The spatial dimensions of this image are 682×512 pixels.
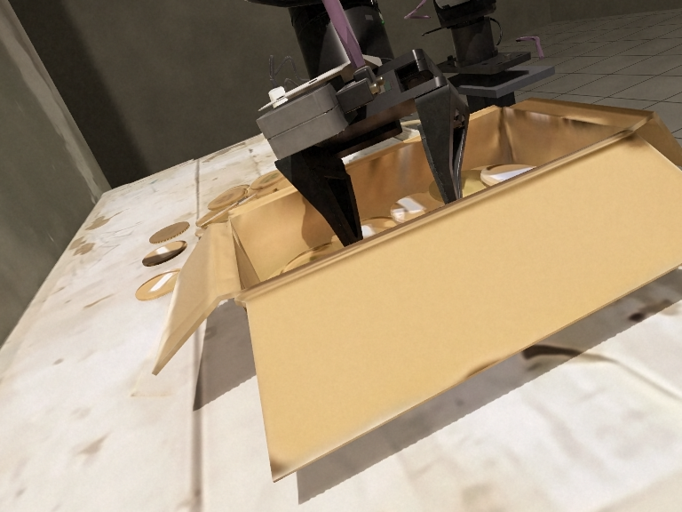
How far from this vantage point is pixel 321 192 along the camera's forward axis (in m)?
0.32

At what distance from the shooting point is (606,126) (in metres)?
0.30

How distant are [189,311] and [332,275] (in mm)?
91

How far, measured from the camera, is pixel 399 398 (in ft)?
0.68

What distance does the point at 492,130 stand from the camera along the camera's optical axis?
407 millimetres

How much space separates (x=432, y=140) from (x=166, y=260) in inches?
15.02

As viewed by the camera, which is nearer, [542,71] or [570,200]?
[570,200]

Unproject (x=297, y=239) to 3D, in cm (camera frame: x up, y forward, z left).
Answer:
(1.3, 39.3, 3.4)

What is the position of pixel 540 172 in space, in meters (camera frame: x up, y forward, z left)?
(0.045, 0.269, -0.106)

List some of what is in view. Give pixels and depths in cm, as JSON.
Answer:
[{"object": "golden-tan disk", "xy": [272, 177], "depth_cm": 68.7}, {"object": "shiny disk", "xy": [158, 256], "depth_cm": 58.6}]

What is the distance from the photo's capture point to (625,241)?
23.4 cm

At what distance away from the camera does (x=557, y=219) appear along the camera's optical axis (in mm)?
247

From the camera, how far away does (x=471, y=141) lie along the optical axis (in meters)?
0.41

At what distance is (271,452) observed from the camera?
20.1 centimetres

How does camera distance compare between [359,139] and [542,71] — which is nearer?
[359,139]

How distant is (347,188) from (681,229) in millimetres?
201

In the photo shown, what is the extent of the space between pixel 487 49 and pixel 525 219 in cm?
64.6

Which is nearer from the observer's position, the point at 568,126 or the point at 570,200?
the point at 570,200
